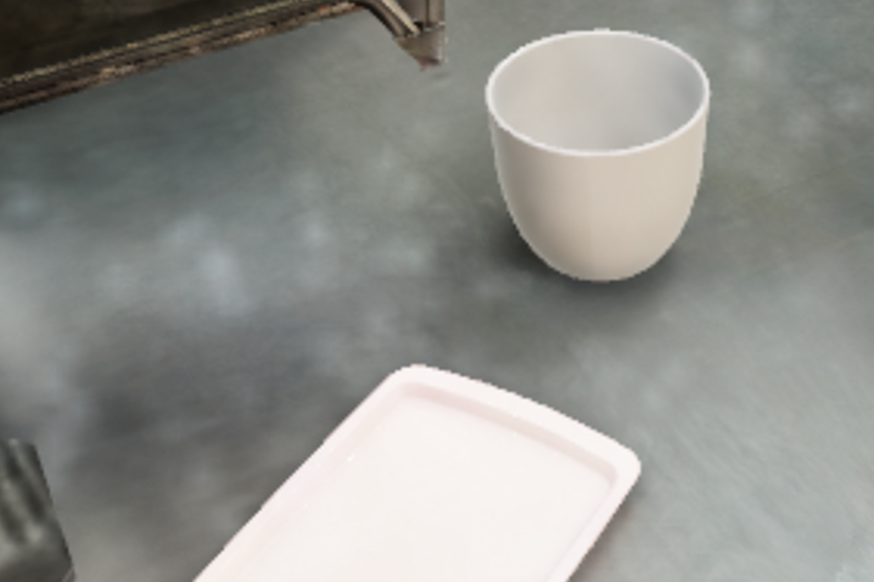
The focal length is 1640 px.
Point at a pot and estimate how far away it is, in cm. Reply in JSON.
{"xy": [608, 122], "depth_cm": 100.0}
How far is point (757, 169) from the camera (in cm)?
103.4
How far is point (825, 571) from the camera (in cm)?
76.8
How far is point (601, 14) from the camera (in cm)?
120.6
